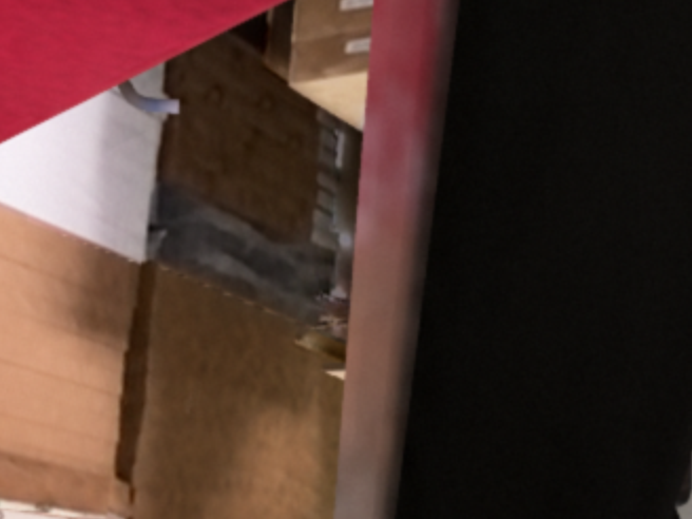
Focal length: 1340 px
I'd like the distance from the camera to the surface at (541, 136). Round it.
3 centimetres

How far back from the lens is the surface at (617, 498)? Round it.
3 centimetres

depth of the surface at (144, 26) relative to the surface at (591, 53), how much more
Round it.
40 centimetres

